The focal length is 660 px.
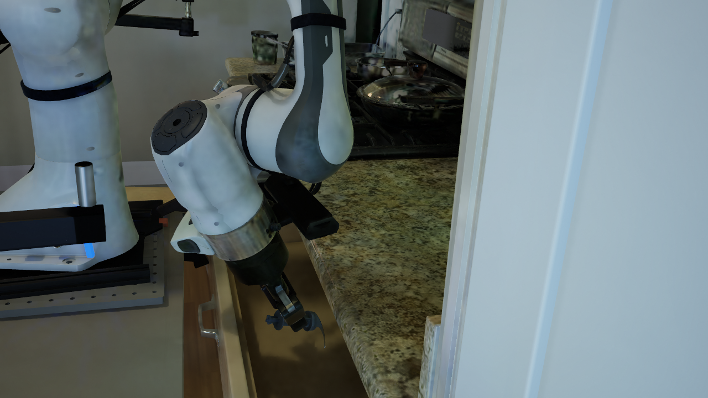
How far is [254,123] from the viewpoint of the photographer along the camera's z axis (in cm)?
72.2

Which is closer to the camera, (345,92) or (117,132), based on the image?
(345,92)

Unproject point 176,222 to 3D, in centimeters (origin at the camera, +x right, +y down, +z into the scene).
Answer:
(-30.2, 4.0, 112.2)

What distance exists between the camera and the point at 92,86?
32.77 inches

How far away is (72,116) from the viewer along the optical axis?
2.767ft

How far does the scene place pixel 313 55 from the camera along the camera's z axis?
0.690 m

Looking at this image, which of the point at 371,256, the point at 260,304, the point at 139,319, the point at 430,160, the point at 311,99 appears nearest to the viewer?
the point at 311,99

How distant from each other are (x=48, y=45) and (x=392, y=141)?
0.790 m

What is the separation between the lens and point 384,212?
3.687ft

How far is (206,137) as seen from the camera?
0.678 metres

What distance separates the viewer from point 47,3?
28.66 inches

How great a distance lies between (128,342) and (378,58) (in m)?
1.390

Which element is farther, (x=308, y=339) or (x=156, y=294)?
(x=308, y=339)

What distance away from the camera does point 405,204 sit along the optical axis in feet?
3.808

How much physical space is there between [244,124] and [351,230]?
368 mm

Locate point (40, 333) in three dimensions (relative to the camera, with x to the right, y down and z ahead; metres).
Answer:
(-0.382, 0.164, 0.804)

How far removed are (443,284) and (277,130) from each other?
34.1 centimetres
